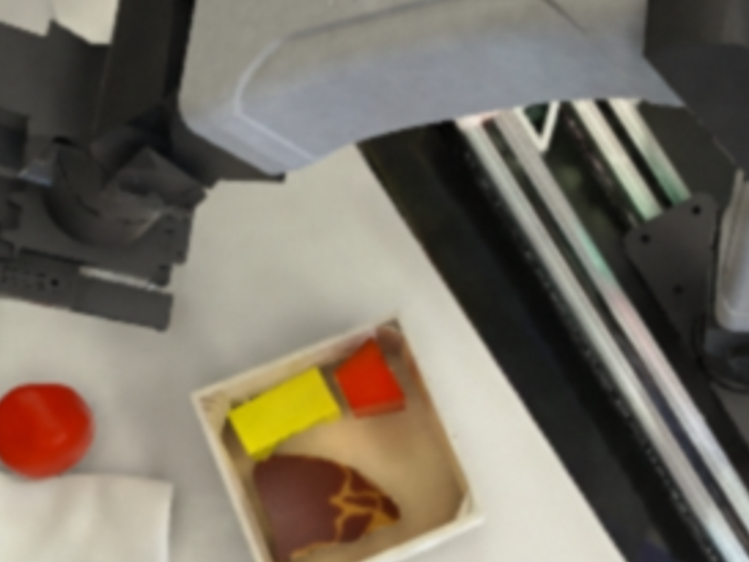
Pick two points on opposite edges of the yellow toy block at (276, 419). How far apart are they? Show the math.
Real size ≈ 6.1 cm
Endpoints: (239, 438), (331, 392)
Size in pixels = √((331 − 239)² + (438 − 392)²) = 103 px
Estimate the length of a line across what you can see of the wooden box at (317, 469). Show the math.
Real size ≈ 13.0 cm
Endpoints: (233, 503), (446, 417)
Size in pixels = √((446 − 233)² + (503 − 417)²) = 230 px
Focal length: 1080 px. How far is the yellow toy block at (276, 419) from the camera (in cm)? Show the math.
Depth = focal length × real size / size in pixels = 1080 × 6.1 / 103 = 64.0 cm
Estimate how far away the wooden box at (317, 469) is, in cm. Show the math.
Depth = focal length × real size / size in pixels = 1080 × 13.0 / 230 = 61.0 cm
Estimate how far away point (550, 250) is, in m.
0.71
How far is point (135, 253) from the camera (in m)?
0.56
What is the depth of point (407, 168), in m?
0.76
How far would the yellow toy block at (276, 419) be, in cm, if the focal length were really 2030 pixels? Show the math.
Depth = focal length × real size / size in pixels = 2030 × 6.1 / 103 = 120.2 cm
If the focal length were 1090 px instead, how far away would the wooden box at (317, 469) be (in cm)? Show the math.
Depth = focal length × real size / size in pixels = 1090 × 13.0 / 230 = 61.6 cm
